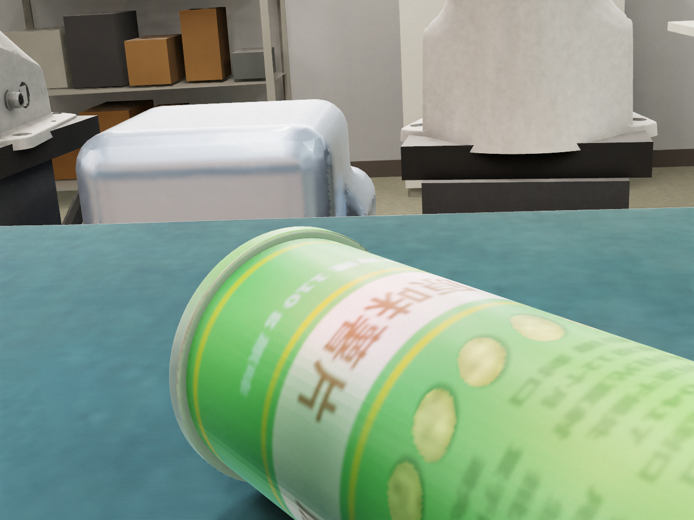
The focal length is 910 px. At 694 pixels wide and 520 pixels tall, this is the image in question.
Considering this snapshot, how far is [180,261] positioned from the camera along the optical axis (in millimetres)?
478

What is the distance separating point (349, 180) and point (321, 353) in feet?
2.171

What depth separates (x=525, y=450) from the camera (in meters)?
0.148

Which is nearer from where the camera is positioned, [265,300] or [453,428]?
[453,428]

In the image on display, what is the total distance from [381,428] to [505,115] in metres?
0.477

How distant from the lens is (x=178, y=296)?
424 millimetres

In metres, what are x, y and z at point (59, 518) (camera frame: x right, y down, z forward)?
(-0.079, 0.071, 0.250)

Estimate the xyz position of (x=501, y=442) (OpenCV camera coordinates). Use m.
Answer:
(0.026, 0.030, 0.152)

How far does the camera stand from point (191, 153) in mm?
708

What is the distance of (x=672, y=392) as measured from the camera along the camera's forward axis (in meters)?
0.145

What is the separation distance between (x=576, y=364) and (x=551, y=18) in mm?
489

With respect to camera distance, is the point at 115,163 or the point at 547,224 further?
the point at 115,163

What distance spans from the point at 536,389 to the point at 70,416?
202 millimetres

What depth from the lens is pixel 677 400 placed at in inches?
5.63

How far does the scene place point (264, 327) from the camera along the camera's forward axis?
0.210 metres

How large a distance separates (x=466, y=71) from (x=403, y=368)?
0.488 meters

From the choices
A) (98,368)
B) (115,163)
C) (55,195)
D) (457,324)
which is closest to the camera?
(457,324)

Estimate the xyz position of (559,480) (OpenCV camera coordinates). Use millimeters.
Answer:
(33, 34, 141)

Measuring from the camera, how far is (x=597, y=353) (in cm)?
16.1

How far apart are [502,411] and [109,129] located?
2.141 feet

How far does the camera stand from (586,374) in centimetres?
15.5

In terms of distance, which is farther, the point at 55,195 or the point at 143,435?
the point at 55,195

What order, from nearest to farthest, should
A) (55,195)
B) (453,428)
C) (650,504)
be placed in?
(650,504) → (453,428) → (55,195)
